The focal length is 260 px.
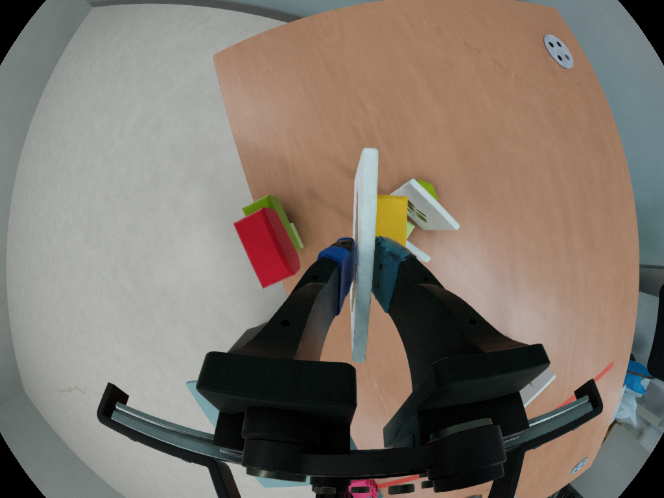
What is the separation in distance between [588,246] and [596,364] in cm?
28.9

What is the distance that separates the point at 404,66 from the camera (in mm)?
283

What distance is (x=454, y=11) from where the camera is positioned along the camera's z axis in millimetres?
263

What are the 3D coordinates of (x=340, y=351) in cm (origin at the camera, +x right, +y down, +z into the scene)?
(1.2, 13.7, 32.9)

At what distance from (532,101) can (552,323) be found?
0.358 metres

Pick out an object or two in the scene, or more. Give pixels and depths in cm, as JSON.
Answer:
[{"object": "white card", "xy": [392, 213], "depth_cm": 17.0}]

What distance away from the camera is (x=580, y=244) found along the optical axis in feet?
0.964

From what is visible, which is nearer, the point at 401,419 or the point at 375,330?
the point at 401,419

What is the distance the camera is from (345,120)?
0.971 feet

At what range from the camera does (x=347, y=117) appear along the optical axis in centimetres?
29.5

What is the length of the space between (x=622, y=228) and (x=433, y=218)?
1.562 feet

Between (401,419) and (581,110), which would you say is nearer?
(401,419)

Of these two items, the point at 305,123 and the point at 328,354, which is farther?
the point at 328,354

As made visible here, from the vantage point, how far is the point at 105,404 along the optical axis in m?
0.049

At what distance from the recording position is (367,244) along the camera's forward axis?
0.095 m

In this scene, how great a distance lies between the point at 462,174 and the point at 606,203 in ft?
1.100

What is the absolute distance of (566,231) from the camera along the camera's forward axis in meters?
0.294

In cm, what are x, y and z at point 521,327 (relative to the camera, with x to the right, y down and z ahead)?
(29.0, 12.0, 31.4)
